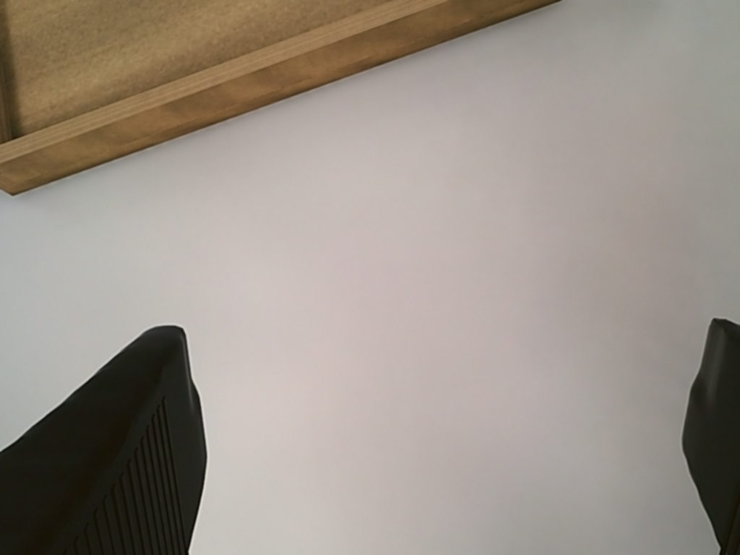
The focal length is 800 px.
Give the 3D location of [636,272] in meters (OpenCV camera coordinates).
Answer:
(0.091, -0.002, 0.273)

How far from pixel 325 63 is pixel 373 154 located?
0.039 metres

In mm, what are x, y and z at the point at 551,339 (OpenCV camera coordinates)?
(62, 21, 273)

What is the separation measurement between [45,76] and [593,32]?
0.745ft

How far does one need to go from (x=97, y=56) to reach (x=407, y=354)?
0.608 feet

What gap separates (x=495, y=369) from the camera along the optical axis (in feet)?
0.901

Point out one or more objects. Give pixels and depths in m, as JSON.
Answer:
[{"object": "wooden tray wall", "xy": [53, 146], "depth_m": 0.311}]

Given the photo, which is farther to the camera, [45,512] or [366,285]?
[366,285]

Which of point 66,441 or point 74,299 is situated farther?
point 74,299

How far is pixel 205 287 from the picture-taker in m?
0.307

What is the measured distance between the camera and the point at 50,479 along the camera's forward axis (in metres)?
0.064

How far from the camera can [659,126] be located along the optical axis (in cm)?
28.5

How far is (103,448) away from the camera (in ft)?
0.226

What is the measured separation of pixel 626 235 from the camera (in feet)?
0.909

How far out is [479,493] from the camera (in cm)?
26.5

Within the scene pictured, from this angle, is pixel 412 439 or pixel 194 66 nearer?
pixel 412 439

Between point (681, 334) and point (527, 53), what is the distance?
0.393 feet

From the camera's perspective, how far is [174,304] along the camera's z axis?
1.009 feet
